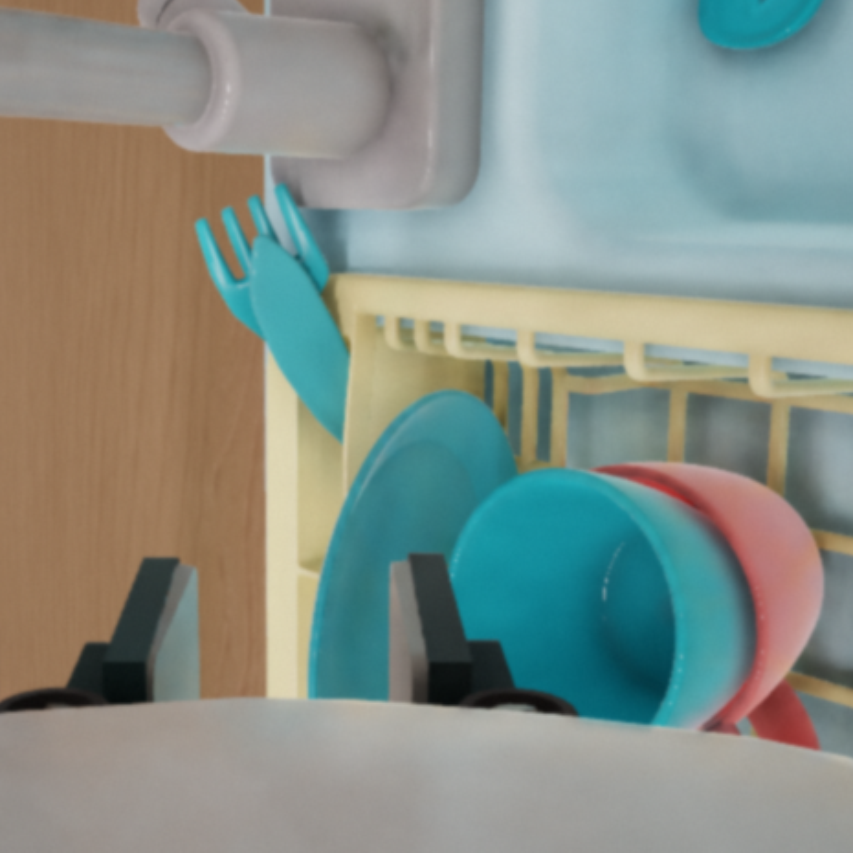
From the lens, the teal scrub brush at (725,24) is about 11.0 inches away.
Aligning the claw with the teal fork at (213,255) in the end effector's frame takes 0.8 inches left and 1.8 inches up.
The TCP must translate sideways to align with the teal scrub brush at (725,24), by 3.6 inches right.
The arm's lateral step to align the jaws with the spot at pixel (675,296) is 2.7 inches right.
To grasp the spot at pixel (776,362), the jaws have to slide right.
The alignment correction needed for the spot at pixel (620,712) in the tool frame is 2.6 inches right and 1.8 inches down.
The up/down offset of the teal scrub brush at (725,24) from the tool axis, in the tool frame, is 3.8 inches up.
